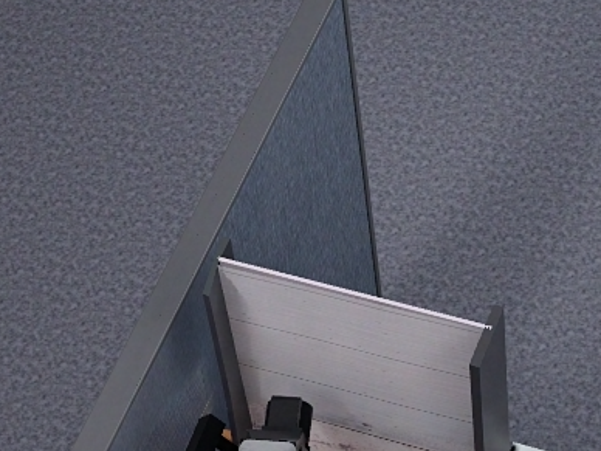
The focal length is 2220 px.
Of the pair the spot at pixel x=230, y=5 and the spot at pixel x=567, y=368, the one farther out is the spot at pixel x=230, y=5.
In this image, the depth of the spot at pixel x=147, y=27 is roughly 427 cm.
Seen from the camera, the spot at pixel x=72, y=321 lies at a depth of 385 cm.
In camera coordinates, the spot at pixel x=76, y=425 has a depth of 371 cm.
